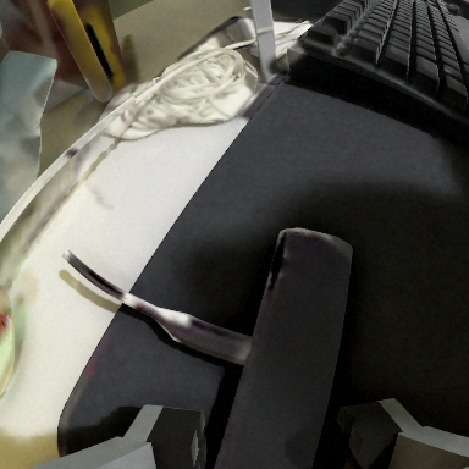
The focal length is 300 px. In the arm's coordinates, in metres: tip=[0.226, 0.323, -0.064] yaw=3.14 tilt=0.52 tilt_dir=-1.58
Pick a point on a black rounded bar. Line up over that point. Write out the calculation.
Black rounded bar: pixel (281, 347)
Going straight down, the gripper lands at: (269, 425)
Offset right in the image ~ 0.003 m
Offset up in the image ~ 0.022 m
Image right, in the arm's axes = (cos(yaw), sin(yaw)) = (cos(3.14), sin(3.14)) = (-1.000, 0.002)
Image up, in the arm's axes = (-sin(yaw), cos(yaw)) = (-0.002, -1.000)
Move = offset right * image right + offset up * image up = 0.003 * (-1.000, 0.002) + 0.022 * (-0.002, -1.000) = (-0.003, -0.022) m
Target = tip + move = (0.226, 0.323) + (-0.003, -0.022) = (0.223, 0.301) m
Distance to move = sqrt((-0.003)**2 + (-0.022)**2) = 0.022 m
Already lined up (within 0.02 m)? 0.022 >= 0.02, so no
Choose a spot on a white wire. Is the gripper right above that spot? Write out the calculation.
White wire: pixel (210, 55)
Going straight down, the gripper lands at: (269, 425)
Offset right in the image ~ -0.028 m
Offset up in the image ~ 0.178 m
Image right, in the arm's axes = (cos(yaw), sin(yaw)) = (cos(3.14), sin(3.14)) = (-1.000, 0.002)
Image up, in the arm's axes = (-sin(yaw), cos(yaw)) = (-0.002, -1.000)
Move = offset right * image right + offset up * image up = -0.028 * (-1.000, 0.002) + 0.178 * (-0.002, -1.000) = (0.028, -0.178) m
Target = tip + move = (0.226, 0.323) + (0.028, -0.178) = (0.254, 0.145) m
Distance to move = sqrt(0.028**2 + (-0.178)**2) = 0.180 m
Lined up (within 0.02 m)? 0.180 >= 0.02, so no
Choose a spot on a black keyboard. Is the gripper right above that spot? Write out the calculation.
Black keyboard: pixel (396, 34)
Going straight down, the gripper lands at: (269, 425)
Offset right in the image ~ 0.095 m
Offset up in the image ~ 0.205 m
Image right, in the arm's axes = (cos(yaw), sin(yaw)) = (cos(3.14), sin(3.14)) = (-1.000, 0.002)
Image up, in the arm's axes = (-sin(yaw), cos(yaw)) = (-0.002, -1.000)
Move = offset right * image right + offset up * image up = 0.095 * (-1.000, 0.002) + 0.205 * (-0.002, -1.000) = (-0.095, -0.205) m
Target = tip + move = (0.226, 0.323) + (-0.095, -0.205) = (0.131, 0.118) m
Distance to move = sqrt((-0.095)**2 + (-0.205)**2) = 0.226 m
Lined up (within 0.02 m)? 0.226 >= 0.02, so no
